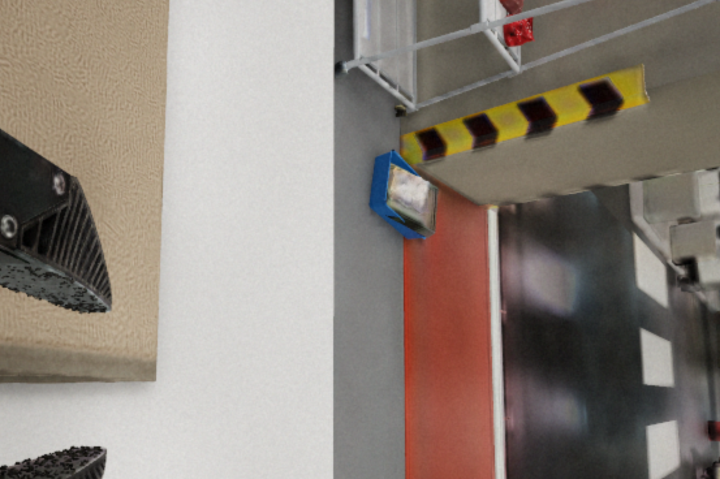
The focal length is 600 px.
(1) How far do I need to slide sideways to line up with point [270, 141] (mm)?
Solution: right 26 mm
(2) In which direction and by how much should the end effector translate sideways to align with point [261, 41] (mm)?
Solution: right 21 mm
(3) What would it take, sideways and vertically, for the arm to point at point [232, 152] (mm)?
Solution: right 8 mm, then up 139 mm
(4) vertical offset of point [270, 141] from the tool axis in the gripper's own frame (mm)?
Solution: up 158 mm
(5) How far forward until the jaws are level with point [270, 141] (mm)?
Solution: roughly 176 mm
